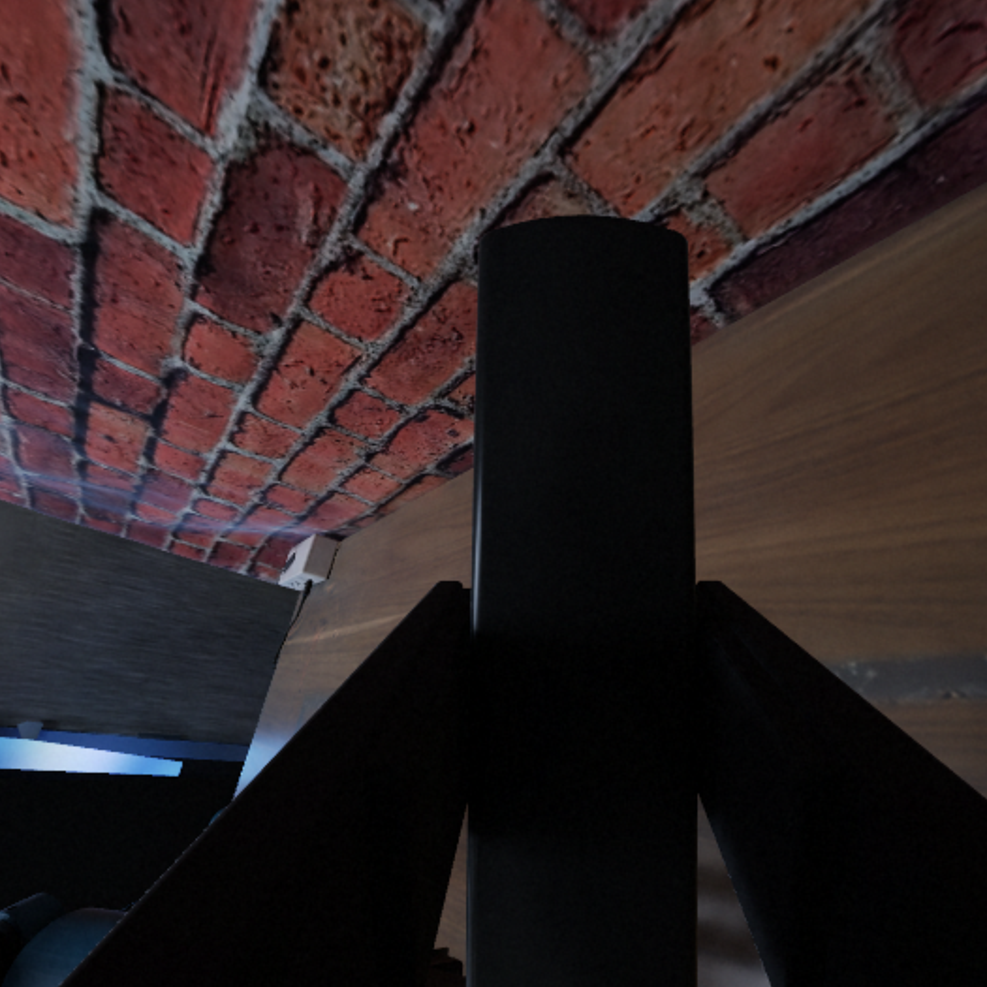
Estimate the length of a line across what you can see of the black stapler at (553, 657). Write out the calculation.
Physical size ≈ 2.6 cm
Edges: (470, 657), (695, 657)
Apparent size = 695 - 470 = 225 px
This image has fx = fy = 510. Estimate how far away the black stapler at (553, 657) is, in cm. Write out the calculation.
Depth = focal length × physical size / apparent size = 510 × 2.6 / 225 = 5.9 cm
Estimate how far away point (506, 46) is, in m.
0.254
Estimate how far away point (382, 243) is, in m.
0.359
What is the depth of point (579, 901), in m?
0.059
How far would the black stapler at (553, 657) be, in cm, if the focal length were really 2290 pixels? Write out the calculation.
Depth = focal length × physical size / apparent size = 2290 × 2.6 / 225 = 26.5 cm
